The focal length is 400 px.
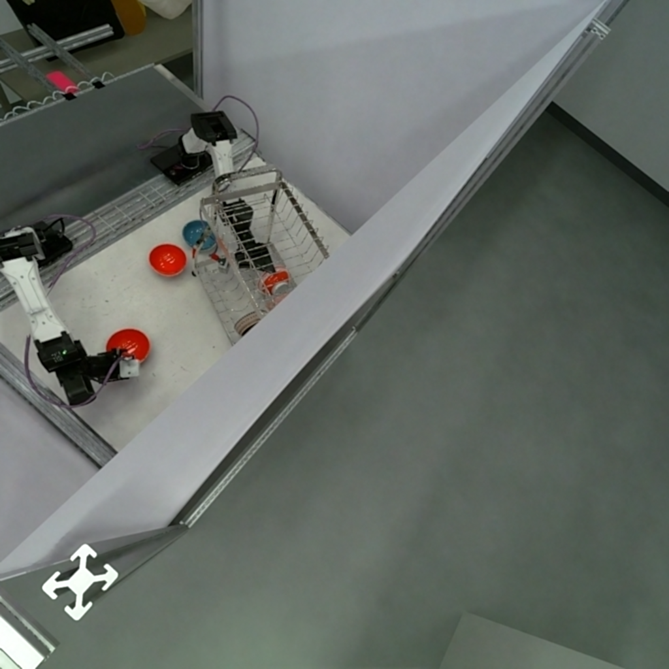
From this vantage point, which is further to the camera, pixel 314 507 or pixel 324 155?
pixel 314 507

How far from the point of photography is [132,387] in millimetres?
1157

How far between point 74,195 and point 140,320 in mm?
514

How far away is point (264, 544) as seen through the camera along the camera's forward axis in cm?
178.2

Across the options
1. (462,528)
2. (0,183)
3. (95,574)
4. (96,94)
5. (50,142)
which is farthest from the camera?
(462,528)

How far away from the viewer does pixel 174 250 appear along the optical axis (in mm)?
1328

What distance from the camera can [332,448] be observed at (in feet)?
6.69

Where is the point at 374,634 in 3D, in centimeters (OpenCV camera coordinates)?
(17.7, 131.6, 176.3)

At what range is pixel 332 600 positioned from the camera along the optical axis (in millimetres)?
1769

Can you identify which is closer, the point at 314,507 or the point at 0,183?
the point at 0,183

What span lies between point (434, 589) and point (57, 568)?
5.291 ft

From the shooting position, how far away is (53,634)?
1.47 metres

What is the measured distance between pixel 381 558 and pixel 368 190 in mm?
1648

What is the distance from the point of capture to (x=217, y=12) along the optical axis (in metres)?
1.38

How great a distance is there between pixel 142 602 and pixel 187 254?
1.37m

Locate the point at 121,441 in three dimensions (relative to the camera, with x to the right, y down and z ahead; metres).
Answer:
(-0.580, 0.293, 1.094)

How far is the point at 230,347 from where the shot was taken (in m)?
1.29
